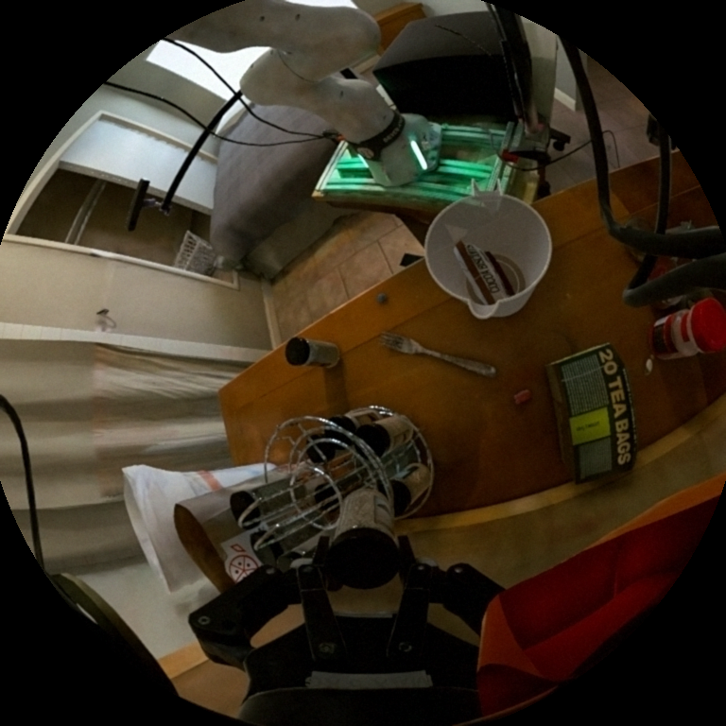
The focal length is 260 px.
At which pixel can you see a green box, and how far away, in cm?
[586, 426], 19.2 cm

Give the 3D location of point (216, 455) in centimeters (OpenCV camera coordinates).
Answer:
(-63.7, 40.2, 97.7)

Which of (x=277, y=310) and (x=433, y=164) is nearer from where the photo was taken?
(x=433, y=164)

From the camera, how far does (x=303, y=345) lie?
1.258 ft

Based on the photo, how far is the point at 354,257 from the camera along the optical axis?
1550 mm

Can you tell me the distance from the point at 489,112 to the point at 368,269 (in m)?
1.15

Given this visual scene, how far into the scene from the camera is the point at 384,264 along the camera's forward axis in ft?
4.71

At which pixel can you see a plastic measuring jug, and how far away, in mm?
[512, 216], 235 mm

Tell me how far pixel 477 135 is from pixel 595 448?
24.31 inches

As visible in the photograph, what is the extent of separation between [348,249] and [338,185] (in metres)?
1.04

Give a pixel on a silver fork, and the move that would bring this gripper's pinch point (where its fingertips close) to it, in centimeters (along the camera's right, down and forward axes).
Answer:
(413, 346), offset (7.4, -14.8, 23.8)

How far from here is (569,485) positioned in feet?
0.79

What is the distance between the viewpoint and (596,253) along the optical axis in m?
0.24

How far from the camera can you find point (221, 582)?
229 mm

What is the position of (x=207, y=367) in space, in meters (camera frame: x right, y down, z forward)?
(-0.760, 0.021, 1.131)

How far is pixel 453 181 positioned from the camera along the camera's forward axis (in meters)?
0.45

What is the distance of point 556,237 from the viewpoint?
273 millimetres

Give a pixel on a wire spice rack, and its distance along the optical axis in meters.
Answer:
(381,475), 0.214 meters

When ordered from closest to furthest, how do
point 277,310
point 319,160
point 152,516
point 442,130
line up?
point 152,516 < point 442,130 < point 319,160 < point 277,310

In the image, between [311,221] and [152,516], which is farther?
[311,221]

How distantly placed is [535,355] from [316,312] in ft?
5.01
